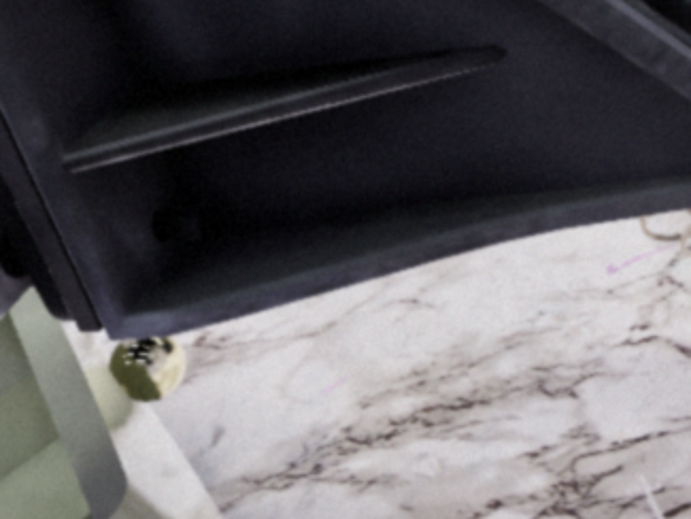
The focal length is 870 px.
Report the depth value at the surface at (x=241, y=84).
Answer: 10.5cm
The surface at (x=607, y=120) is how far from the camera?
Answer: 10.1cm
is the surface at (x=302, y=186) closer than 24cm to the camera
Yes or no?
Answer: yes
depth of the surface at (x=160, y=243)
Answer: 11.5cm
what depth is the surface at (x=169, y=309) at
Answer: 10.6cm
How far does the surface at (x=413, y=245) sit from the surface at (x=241, y=84)?
Answer: 2.7cm
How far is the surface at (x=413, y=245) from where the picture was taken?
Answer: 10.6cm
